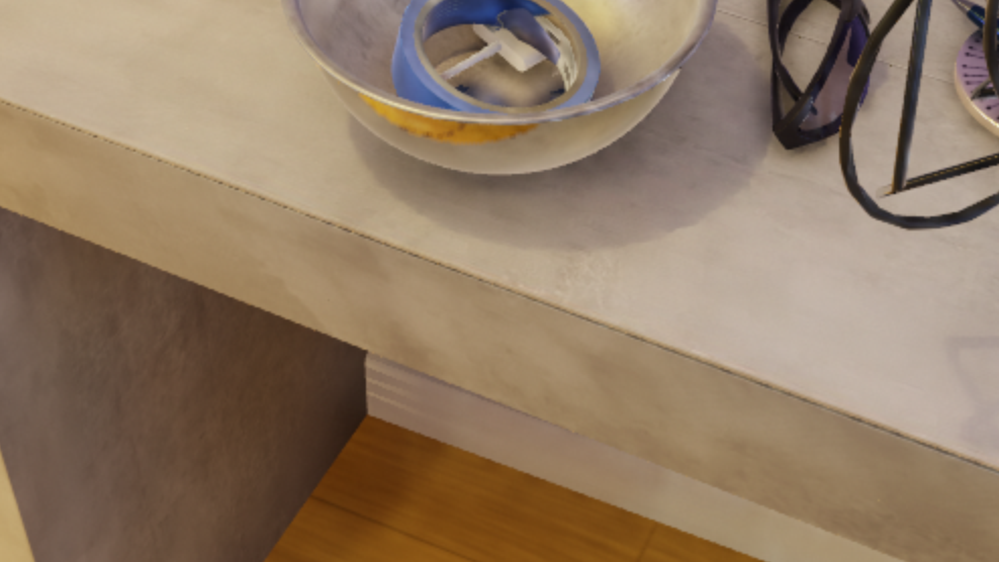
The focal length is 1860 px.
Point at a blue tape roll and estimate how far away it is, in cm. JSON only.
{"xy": [561, 33], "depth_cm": 89.3}
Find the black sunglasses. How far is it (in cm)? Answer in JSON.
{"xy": [822, 104], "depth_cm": 87.6}
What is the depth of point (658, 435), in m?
0.850
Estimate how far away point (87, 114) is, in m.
0.893
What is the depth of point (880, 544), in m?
0.831
